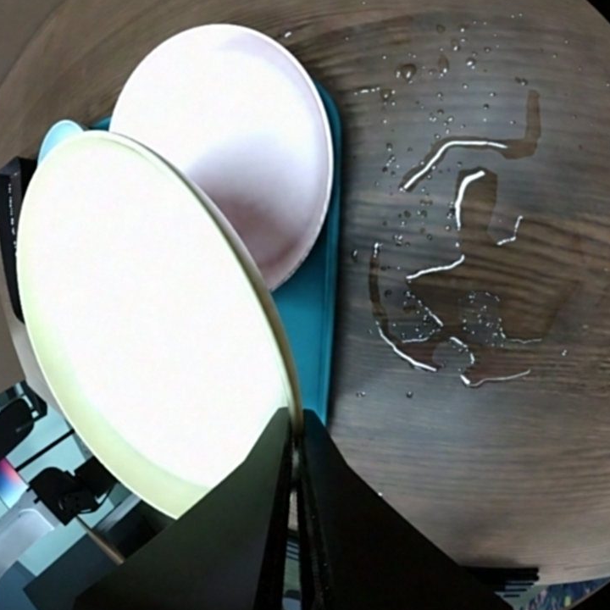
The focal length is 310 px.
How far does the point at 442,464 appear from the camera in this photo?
0.207 m

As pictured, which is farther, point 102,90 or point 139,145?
point 102,90

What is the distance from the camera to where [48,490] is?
28.6 cm

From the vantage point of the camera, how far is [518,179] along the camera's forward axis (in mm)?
134

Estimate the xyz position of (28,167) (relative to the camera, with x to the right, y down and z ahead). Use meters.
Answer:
(-0.375, -0.186, 0.278)

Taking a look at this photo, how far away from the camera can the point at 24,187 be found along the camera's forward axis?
0.281m

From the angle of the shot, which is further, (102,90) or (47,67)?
(47,67)

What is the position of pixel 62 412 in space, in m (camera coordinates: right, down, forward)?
(-0.570, 0.253, 0.553)

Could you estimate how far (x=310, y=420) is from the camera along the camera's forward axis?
3.20 inches

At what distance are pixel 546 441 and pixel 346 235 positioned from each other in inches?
8.28

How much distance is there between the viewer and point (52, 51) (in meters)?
0.239

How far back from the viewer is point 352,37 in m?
0.139

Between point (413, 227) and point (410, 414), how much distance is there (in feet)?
0.420

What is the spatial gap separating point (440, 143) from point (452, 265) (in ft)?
0.227

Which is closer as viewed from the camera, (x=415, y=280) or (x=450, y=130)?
(x=450, y=130)

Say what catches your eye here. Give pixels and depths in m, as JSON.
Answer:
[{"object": "pale yellow plate", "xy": [168, 357], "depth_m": 0.112}]

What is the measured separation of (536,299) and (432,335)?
2.73 inches

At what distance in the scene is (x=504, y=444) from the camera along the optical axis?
7.17 inches
